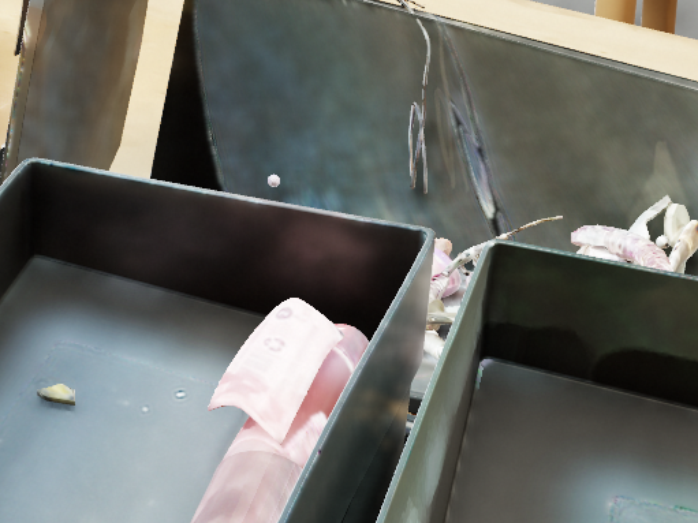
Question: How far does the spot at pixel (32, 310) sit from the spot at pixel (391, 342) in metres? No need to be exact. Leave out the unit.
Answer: 0.10

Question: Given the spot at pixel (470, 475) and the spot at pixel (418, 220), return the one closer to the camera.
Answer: spot at pixel (470, 475)

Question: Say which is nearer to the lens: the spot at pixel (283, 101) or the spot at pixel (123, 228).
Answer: spot at pixel (123, 228)

